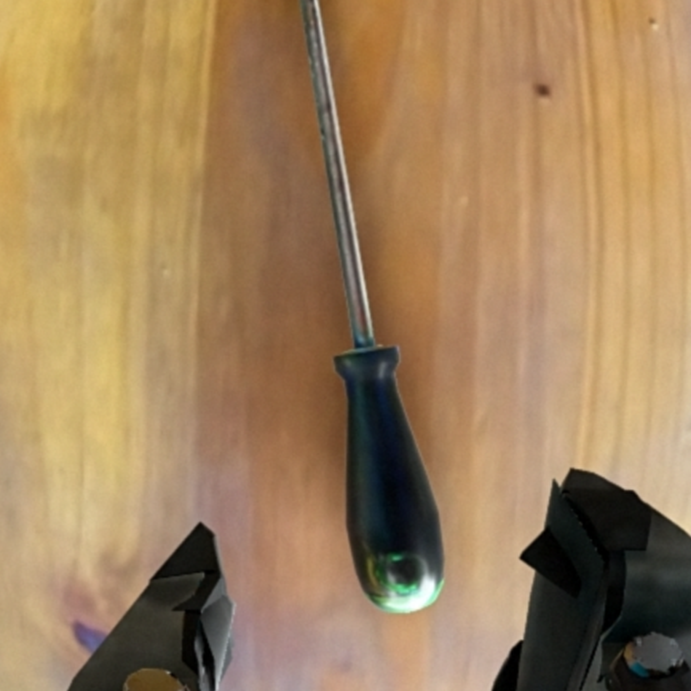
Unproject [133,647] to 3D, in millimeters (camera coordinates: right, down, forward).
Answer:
(-32, 47, 83)

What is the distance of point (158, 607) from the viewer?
0.091 metres

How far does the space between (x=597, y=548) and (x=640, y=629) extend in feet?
0.048

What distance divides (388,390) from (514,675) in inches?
3.16

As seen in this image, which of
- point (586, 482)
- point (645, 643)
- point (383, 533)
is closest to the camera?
point (645, 643)

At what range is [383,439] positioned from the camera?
0.160 meters

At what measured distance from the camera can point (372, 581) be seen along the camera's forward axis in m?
0.159

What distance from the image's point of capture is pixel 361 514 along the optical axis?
0.523 ft

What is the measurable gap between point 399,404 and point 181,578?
8.3 cm

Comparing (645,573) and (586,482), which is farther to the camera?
(586,482)

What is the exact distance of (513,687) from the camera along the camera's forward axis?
11.3 centimetres

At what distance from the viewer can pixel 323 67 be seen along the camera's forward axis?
6.55 inches

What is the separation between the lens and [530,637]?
104 millimetres

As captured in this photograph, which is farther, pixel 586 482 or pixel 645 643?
pixel 586 482

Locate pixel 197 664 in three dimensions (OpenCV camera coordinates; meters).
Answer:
(-0.022, 0.048, 0.081)

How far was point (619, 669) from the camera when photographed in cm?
6.5

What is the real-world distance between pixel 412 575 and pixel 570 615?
0.073 meters

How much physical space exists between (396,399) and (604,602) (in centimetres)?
9.3

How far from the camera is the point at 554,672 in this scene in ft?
0.301

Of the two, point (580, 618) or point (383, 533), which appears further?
point (383, 533)

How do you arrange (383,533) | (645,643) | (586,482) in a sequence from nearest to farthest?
(645,643) < (586,482) < (383,533)

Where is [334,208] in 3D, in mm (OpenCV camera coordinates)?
(-3, -38, 167)
